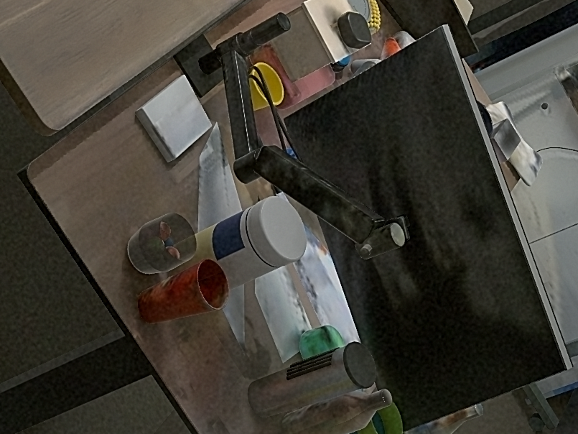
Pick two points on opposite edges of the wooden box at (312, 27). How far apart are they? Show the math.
Actual size ≈ 11.9 cm
Edges: (300, 5), (330, 62)
Size in pixels = sqrt((330 - 300)^2 + (62 - 5)^2) = 64 px
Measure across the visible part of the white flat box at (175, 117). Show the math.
Actual size ≈ 10.5 cm
Edges: (158, 92), (192, 143)
Size in pixels = sqrt((192 - 158)^2 + (143 - 92)^2) = 61 px
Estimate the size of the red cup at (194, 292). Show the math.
Actual size ≈ 14.7 cm
Edges: (143, 318), (226, 277)
Size in pixels = sqrt((226 - 143)^2 + (318 - 277)^2) = 93 px
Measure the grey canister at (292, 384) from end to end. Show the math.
Actual size ≈ 22.3 cm
Edges: (247, 397), (374, 361)
Size in pixels = sqrt((374 - 247)^2 + (397 - 361)^2) = 132 px
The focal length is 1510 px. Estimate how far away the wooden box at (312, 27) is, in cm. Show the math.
Distance from the camera = focal length * actual size / size in pixels = 1510 * 11.9 / 64 = 280.8 cm
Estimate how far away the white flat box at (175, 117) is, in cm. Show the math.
Distance from the camera = focal length * actual size / size in pixels = 1510 * 10.5 / 61 = 259.9 cm
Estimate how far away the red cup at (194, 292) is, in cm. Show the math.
Distance from the camera = focal length * actual size / size in pixels = 1510 * 14.7 / 93 = 238.7 cm
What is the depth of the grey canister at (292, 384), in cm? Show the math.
Distance from the camera = focal length * actual size / size in pixels = 1510 * 22.3 / 132 = 255.1 cm
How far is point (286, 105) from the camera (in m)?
2.86
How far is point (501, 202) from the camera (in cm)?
241.0
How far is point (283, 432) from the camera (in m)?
2.50
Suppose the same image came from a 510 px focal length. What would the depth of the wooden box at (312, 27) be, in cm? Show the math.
Distance from the camera = focal length * actual size / size in pixels = 510 * 11.9 / 64 = 94.8 cm
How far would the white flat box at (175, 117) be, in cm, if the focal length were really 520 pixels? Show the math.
Distance from the camera = focal length * actual size / size in pixels = 520 * 10.5 / 61 = 89.5 cm
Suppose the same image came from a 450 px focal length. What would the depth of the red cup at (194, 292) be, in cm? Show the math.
Distance from the camera = focal length * actual size / size in pixels = 450 * 14.7 / 93 = 71.1 cm
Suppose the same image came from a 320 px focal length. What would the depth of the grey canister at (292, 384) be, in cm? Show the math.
Distance from the camera = focal length * actual size / size in pixels = 320 * 22.3 / 132 = 54.1 cm
